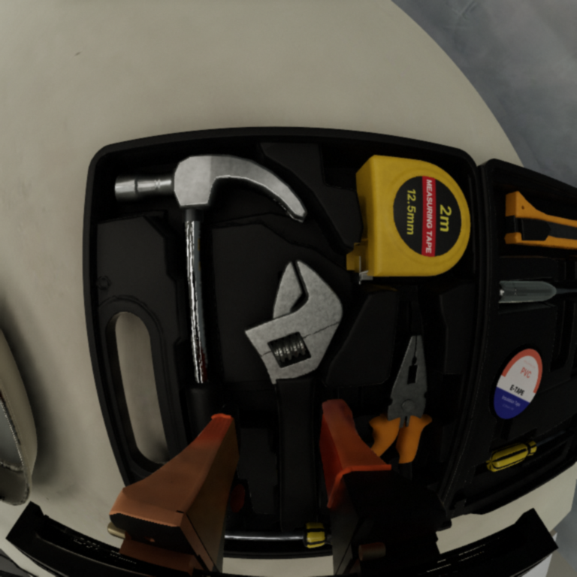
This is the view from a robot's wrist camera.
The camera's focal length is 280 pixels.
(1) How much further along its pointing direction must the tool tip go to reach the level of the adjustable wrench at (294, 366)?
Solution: 18 millimeters
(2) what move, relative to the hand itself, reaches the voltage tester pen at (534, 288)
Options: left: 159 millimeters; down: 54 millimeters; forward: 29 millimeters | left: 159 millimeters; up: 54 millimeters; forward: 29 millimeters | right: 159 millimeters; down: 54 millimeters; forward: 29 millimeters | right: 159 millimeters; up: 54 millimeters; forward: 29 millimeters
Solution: right: 159 millimeters; up: 54 millimeters; forward: 29 millimeters
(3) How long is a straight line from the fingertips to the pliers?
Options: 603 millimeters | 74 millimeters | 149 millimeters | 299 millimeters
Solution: 74 millimeters
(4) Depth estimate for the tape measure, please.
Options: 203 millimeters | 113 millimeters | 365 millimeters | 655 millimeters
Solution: 113 millimeters
